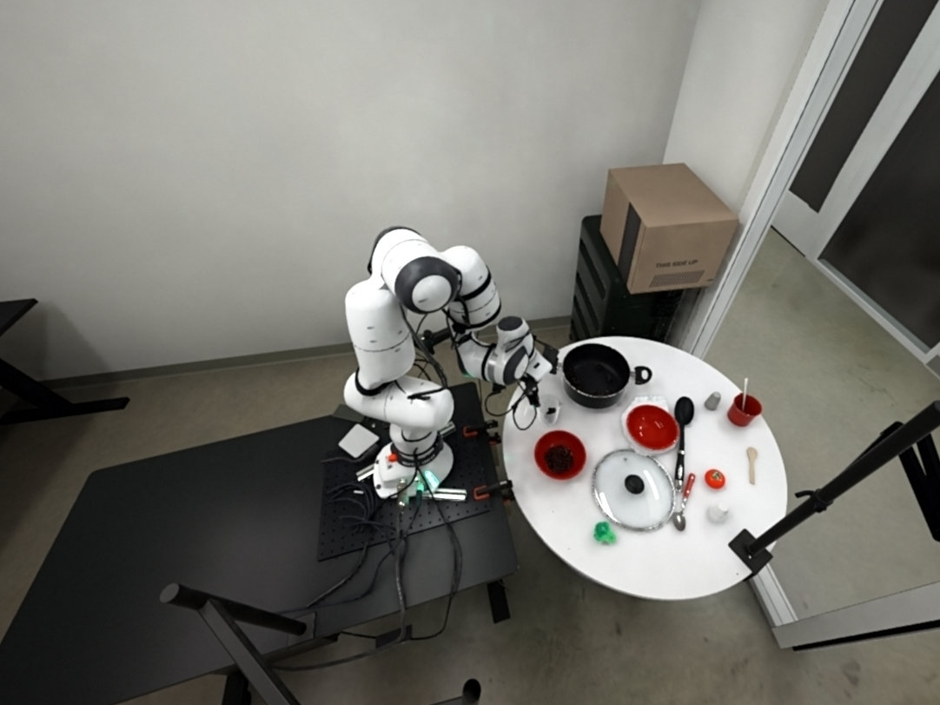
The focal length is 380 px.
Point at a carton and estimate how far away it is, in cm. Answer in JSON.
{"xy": [651, 229], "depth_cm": 128.5}
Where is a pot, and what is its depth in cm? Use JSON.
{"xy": [587, 374], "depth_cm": 147.6}
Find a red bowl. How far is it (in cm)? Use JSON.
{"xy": [558, 435], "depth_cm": 125.8}
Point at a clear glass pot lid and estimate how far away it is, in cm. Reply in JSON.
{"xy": [636, 487], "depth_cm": 112.0}
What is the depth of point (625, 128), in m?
1.748
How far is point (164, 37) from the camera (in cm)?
130.5
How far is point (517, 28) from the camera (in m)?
1.429
